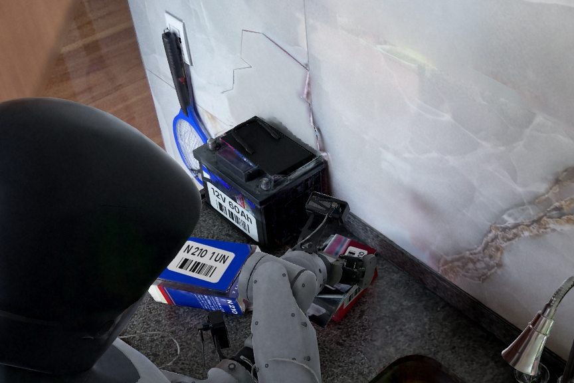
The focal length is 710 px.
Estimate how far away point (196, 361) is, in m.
1.279
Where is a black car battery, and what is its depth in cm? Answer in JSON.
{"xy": [269, 210], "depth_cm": 142.2}
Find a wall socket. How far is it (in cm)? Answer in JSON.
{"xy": [172, 19], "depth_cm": 166.3}
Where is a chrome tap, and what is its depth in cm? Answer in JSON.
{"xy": [535, 332], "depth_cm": 93.1}
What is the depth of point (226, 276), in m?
1.355
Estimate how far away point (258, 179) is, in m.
1.421
